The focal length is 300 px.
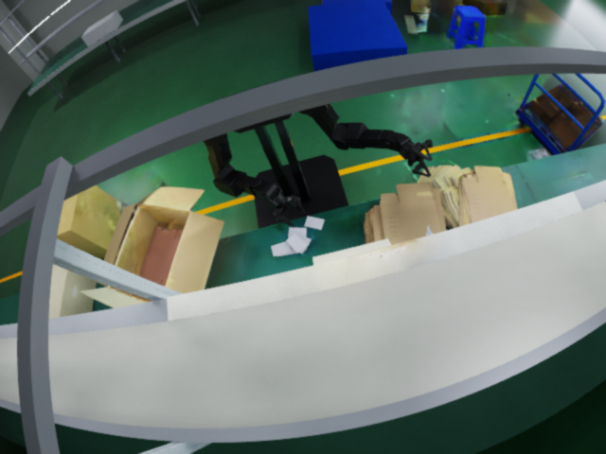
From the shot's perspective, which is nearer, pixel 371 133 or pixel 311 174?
pixel 371 133

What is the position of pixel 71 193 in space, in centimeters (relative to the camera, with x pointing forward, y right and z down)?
(51.1, -50.0, -7.3)

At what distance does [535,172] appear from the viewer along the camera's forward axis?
1255 mm

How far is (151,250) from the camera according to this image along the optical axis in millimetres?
1457

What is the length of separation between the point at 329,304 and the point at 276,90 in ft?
1.614

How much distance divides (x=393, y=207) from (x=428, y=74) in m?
0.837

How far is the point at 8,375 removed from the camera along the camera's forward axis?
2.515 feet

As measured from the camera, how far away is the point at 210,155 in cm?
124.3

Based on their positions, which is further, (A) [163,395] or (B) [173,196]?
(B) [173,196]

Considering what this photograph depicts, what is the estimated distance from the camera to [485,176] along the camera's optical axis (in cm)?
122.3

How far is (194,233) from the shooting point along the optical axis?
1229mm

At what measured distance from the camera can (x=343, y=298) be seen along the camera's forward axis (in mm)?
706

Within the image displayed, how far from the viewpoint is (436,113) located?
7.817ft

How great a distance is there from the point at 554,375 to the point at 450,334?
2.902ft

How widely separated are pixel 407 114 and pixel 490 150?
794mm

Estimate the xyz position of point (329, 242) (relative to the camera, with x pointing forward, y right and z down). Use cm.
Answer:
(131.9, 11.9, 6.9)

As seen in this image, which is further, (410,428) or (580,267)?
(410,428)
